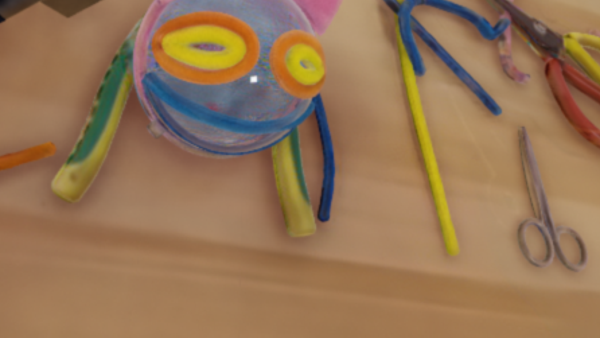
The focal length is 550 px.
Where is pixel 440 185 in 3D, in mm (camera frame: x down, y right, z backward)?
(6, 74, -336)

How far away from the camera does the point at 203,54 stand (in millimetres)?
205

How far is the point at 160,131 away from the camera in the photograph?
236 mm

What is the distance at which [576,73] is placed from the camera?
0.426 metres

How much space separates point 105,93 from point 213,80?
0.066 meters

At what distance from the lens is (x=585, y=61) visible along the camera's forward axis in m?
0.437

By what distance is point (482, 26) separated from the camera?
1.316ft

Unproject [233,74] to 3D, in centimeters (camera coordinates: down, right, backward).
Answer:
(-3.6, -2.7, -20.7)

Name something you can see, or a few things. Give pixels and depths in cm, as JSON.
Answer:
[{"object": "thin blue cord", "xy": [474, 85], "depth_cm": 38.0}, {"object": "large scissors", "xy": [530, 31], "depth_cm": 42.2}]

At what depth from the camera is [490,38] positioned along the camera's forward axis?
40.4cm

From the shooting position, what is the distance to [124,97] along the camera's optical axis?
0.810 ft

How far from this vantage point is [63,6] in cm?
22.8
